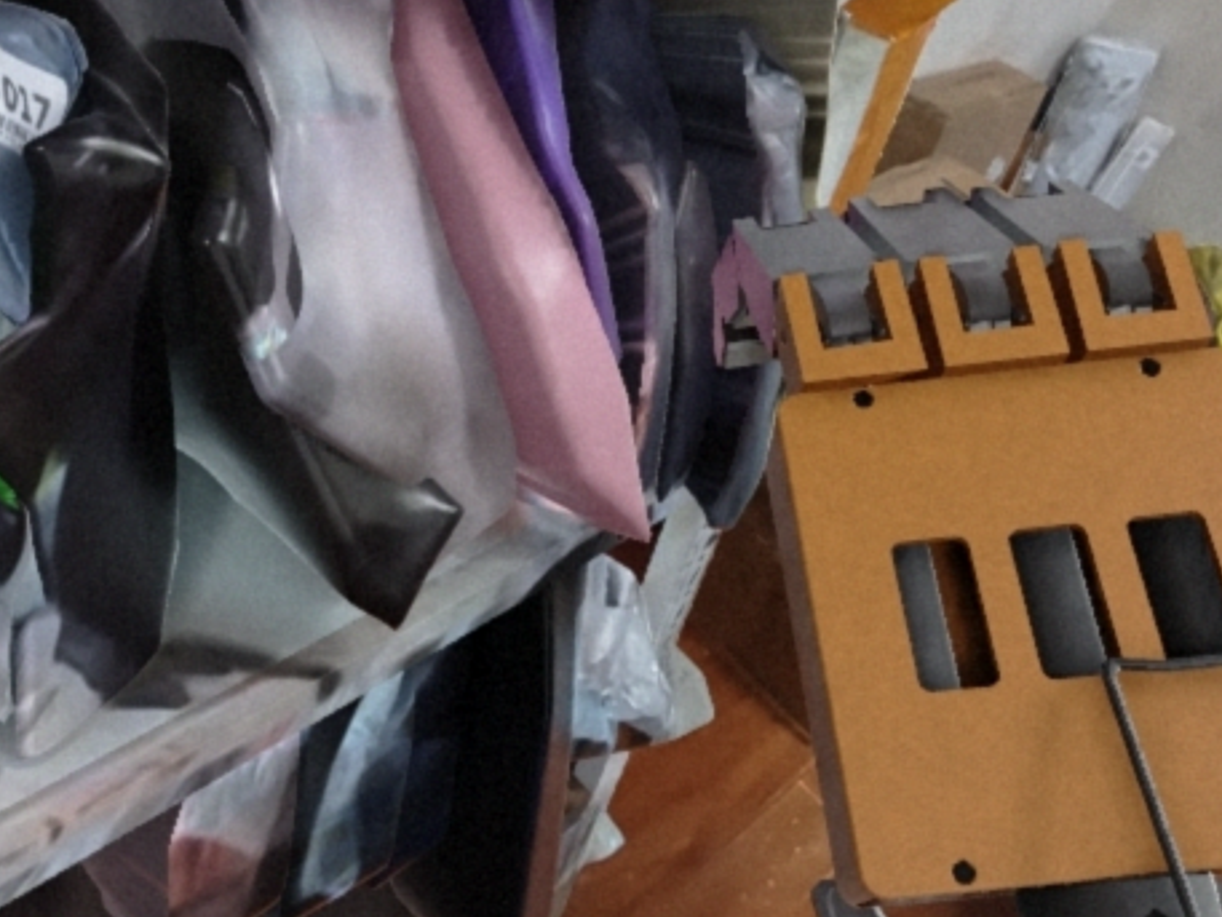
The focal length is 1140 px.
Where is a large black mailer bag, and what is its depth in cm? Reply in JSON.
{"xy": [105, 407], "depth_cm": 55.1}
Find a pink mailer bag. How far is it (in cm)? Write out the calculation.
Pixel: (479, 172)
Endpoints: (441, 228), (550, 194)
Apparent span = sqrt((550 - 441)^2 + (228 - 194)^2) = 114 px
Actual span: about 6.8 cm
Depth = focal length * actual span / apparent span = 1140 * 6.8 / 114 = 68.0 cm
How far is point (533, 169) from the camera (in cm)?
68.0
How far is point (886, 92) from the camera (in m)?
0.729
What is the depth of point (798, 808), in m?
1.879
